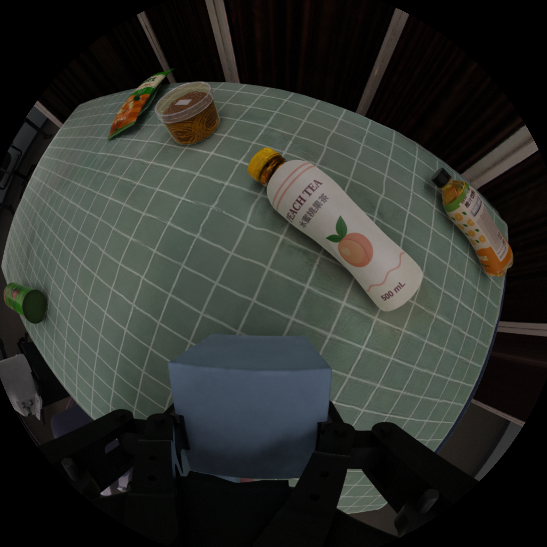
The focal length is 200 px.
distance from the blue cube at pixel (229,407) to the orange drink bottle at pixel (485,246) is roughly 37 cm
The vector from the white drink bottle at pixel (299,206) to the clear round jar at pixel (199,131) has a length of 19 cm.
In the real scene, the spot at (450,320) and the spot at (442,340) are separated by 3 cm, point to point.
The distance from the camera to the white drink bottle at pixel (299,206) is 17 cm.
The range from the camera to the blue cube at pixel (229,407) is 7 cm.
From where the picture was taken, the spot at (262,420) is about 7 cm away.
Between the spot at (379,250) and the spot at (185,229), the nearer to the camera turns out to be the spot at (379,250).
